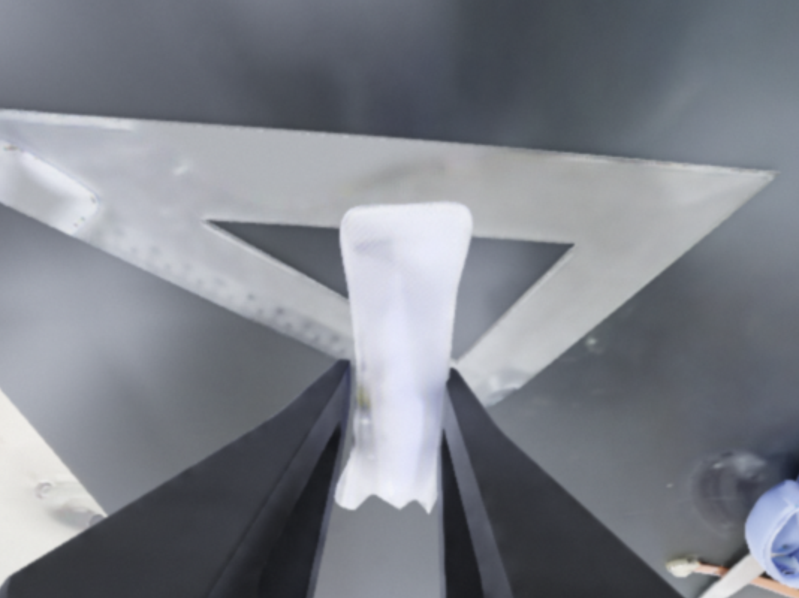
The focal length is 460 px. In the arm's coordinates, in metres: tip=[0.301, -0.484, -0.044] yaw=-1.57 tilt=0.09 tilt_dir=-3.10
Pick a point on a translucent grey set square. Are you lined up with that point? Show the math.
Translucent grey set square: pixel (141, 168)
Spot straight below the gripper: (403, 297)
Offset right in the image ≈ -0.071 m
Offset up in the image ≈ 0.037 m
Image right, in the arm's axes = (cos(yaw), sin(yaw)) = (cos(-1.57), sin(-1.57)) = (0.001, -1.000)
Image up, in the arm's axes = (-sin(yaw), cos(yaw)) = (1.000, 0.001)
Move = offset right · image right + offset up · image up = -0.071 · (0.001, -1.000) + 0.037 · (1.000, 0.001) = (0.037, 0.071) m
Target = tip + move = (0.301, -0.484) + (0.037, 0.071) = (0.338, -0.413) m
Distance to move = √(0.037² + 0.071²) = 0.080 m
Lined up (within 0.02 m)? 0.080 ≥ 0.02, so no
